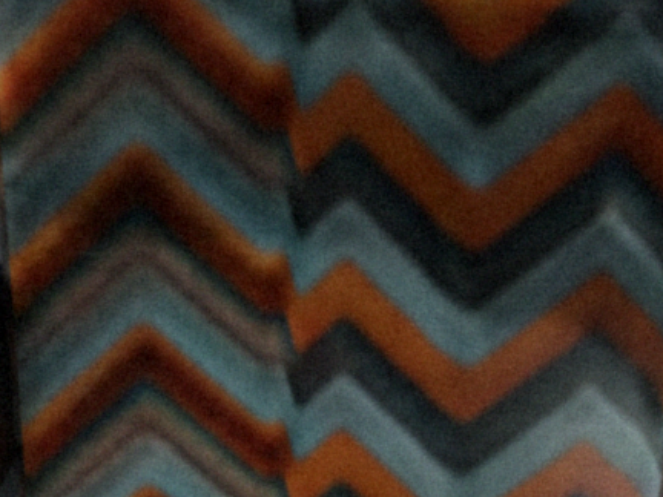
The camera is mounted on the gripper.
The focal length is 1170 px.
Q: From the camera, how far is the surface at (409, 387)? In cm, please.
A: That's 13.9 centimeters.
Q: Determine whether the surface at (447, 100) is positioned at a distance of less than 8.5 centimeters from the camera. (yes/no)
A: No
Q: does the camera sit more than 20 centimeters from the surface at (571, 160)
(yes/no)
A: No
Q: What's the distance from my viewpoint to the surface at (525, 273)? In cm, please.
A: The camera is 13.4 centimeters from the surface at (525, 273).
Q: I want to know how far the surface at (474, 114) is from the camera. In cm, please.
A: Roughly 12.7 centimeters from the viewpoint.
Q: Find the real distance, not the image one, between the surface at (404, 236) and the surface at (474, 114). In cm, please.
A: Close to 1.6 centimeters.
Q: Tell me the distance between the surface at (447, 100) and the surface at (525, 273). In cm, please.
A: Straight line: 2.2 centimeters.
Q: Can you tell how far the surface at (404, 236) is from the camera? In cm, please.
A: The surface at (404, 236) sits about 13.3 centimeters away.
